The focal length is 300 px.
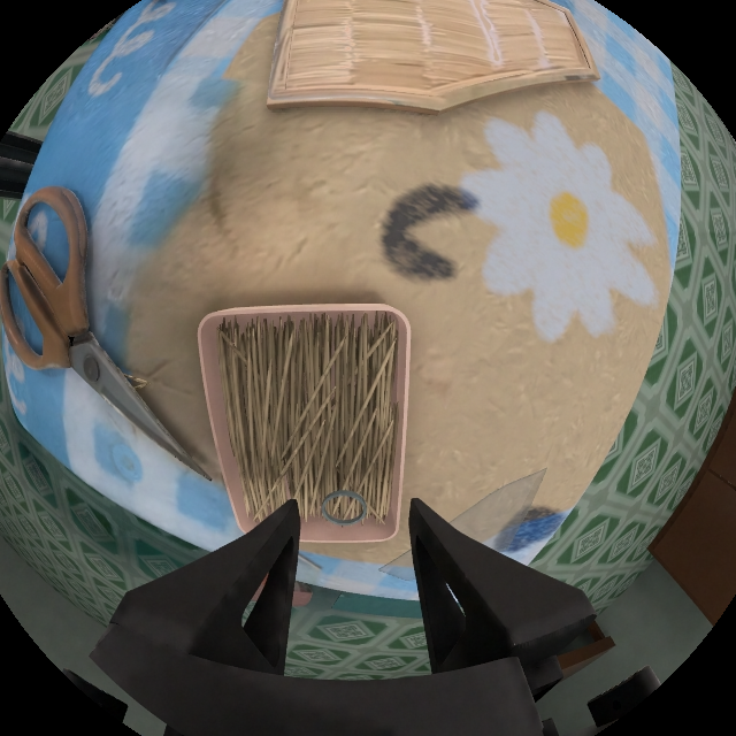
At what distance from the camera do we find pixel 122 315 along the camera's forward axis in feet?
0.370

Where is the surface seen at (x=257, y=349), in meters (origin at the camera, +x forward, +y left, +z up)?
(0.111, 0.044, 0.007)

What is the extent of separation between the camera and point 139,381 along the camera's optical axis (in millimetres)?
120

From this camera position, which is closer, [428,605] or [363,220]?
[428,605]

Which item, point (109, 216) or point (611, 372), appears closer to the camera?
point (109, 216)

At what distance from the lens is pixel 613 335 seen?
0.129 m

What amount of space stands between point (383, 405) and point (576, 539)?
58.86 inches

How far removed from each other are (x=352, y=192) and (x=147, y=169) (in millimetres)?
106

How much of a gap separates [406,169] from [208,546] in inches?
9.50

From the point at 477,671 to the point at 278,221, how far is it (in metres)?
0.143

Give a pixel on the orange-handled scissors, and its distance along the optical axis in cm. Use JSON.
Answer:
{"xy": [59, 308], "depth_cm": 9.6}

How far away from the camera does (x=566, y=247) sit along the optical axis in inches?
4.56

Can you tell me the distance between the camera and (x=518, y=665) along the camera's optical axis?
0.080ft

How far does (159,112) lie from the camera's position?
0.278 ft

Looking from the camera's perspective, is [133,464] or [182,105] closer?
[182,105]

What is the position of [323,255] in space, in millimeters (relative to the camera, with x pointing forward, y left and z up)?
(113, 18, 45)

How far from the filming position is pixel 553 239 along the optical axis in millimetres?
115

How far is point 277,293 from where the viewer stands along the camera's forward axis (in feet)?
0.382
